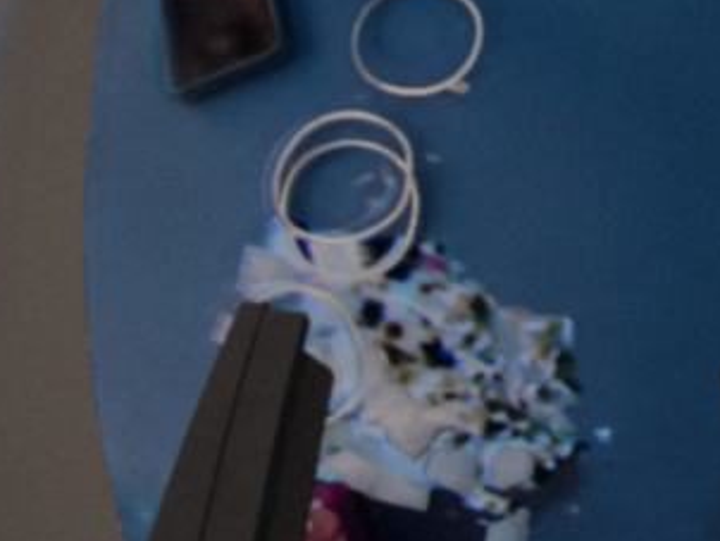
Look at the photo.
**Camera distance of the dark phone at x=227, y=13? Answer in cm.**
31.2 cm

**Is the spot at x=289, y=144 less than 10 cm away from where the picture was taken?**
no

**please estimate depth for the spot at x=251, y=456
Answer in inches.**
3.1 in

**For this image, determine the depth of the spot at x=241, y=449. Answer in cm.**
8.1 cm

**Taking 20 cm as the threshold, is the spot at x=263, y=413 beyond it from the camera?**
no

